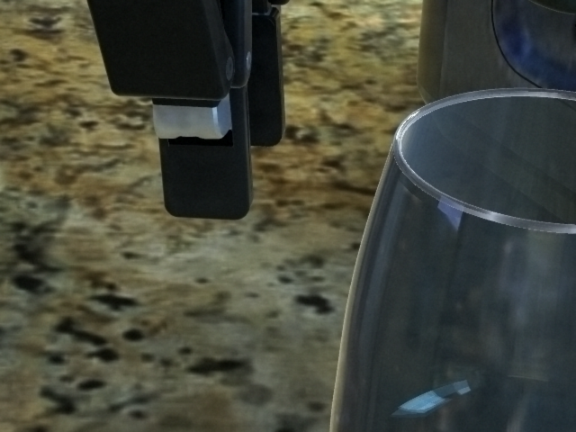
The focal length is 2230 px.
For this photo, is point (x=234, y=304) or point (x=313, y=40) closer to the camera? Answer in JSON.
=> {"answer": "point (x=234, y=304)"}
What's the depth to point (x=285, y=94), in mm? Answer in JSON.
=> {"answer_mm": 697}
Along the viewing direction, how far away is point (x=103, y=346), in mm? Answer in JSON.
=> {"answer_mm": 554}
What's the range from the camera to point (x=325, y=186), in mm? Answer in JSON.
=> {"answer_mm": 641}
